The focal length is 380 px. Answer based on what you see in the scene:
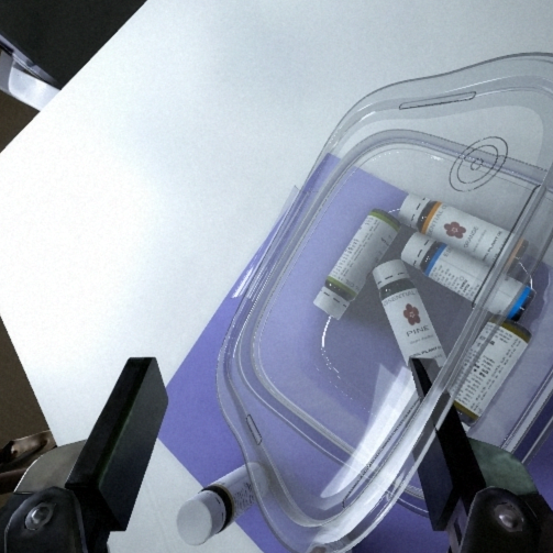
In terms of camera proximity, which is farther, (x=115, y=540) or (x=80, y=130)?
(x=80, y=130)

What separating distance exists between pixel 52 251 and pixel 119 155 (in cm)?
11.6

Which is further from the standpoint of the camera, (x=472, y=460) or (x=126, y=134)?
(x=126, y=134)

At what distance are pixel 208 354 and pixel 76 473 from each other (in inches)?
8.56

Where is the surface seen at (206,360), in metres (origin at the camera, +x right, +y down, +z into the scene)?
(-0.054, 0.065, 0.300)

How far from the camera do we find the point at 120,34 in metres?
0.426

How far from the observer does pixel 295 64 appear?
333mm

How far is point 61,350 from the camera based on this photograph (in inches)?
14.06

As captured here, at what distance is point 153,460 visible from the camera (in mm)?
300

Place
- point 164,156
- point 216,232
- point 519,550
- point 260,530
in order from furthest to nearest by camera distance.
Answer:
point 164,156, point 216,232, point 260,530, point 519,550

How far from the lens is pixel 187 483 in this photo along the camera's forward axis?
28.6cm

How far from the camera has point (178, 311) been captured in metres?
0.321

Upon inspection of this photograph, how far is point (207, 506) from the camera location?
0.637 feet

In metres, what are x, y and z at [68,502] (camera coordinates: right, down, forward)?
(-0.040, 0.044, 0.076)

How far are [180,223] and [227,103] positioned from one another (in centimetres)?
11.9

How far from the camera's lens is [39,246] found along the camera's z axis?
0.397m

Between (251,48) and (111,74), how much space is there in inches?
6.49

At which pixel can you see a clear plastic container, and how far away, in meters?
(327, 429), 0.123 meters
